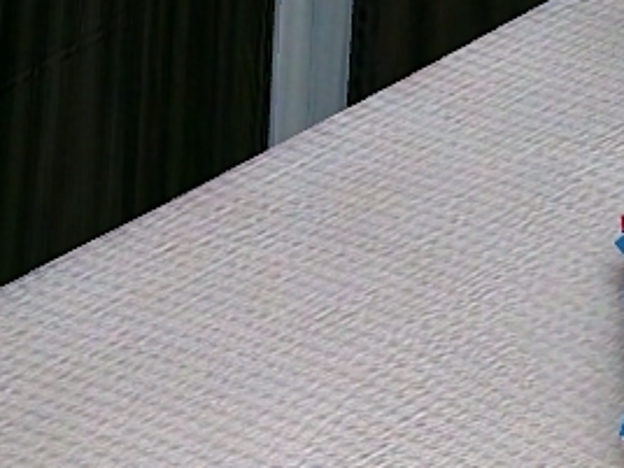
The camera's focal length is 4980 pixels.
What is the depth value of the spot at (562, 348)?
About 2.28 m
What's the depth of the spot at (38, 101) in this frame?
About 2.96 m
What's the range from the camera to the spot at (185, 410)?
About 2.24 m
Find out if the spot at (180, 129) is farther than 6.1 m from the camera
No
